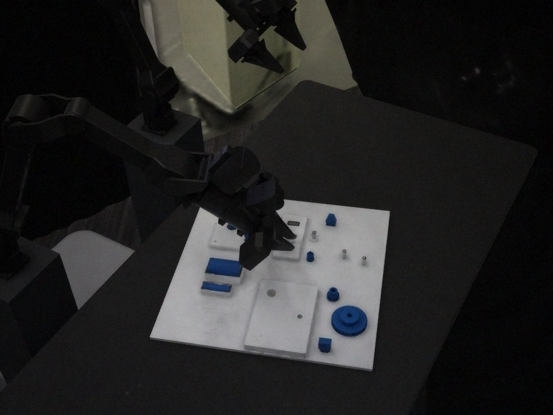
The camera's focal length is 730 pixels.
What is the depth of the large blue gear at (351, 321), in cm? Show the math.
Real span ~ 6.2 cm
Opposite edges: (331, 321), (367, 321)
Span in pixels = 367 - 331 = 36 px
Depth = focal length * real span / span in pixels = 730 * 6.2 / 36 = 125.7 cm
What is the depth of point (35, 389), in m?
1.191
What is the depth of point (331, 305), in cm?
129.6
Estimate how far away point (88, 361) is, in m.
1.228
